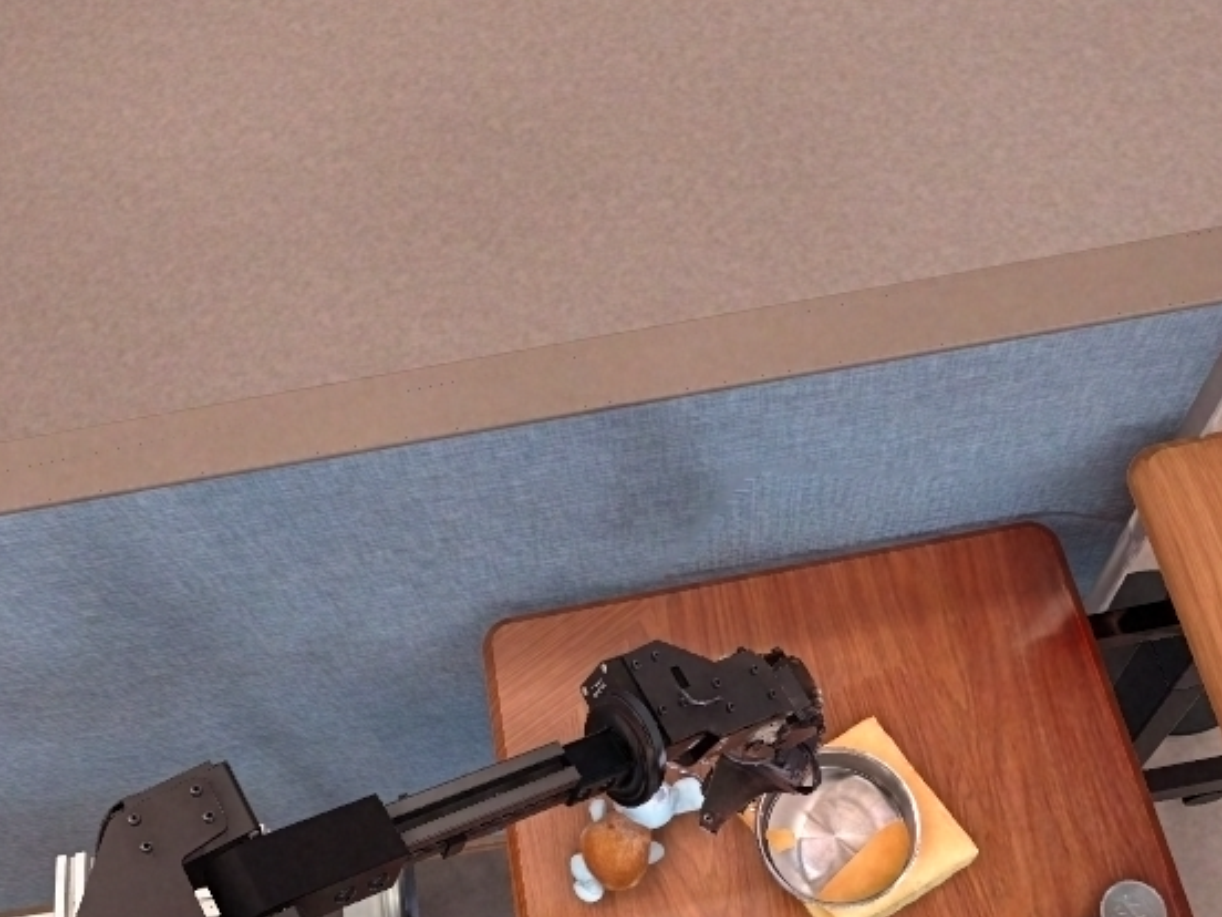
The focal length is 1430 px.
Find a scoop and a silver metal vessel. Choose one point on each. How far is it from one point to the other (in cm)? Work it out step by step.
Scoop: at (1134, 913), depth: about 84.4 cm
Silver metal vessel: at (851, 774), depth: about 89.6 cm
Difference across the image: about 17.4 cm
Depth difference = 89.6 - 84.4 = 5.2 cm
Straight-line distance = sqrt(difference across the image^2 + depth difference^2) = sqrt(17.4^2 + 5.2^2) = 18.2 cm
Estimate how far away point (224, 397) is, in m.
1.857
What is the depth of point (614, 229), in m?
1.894
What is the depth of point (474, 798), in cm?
58.3
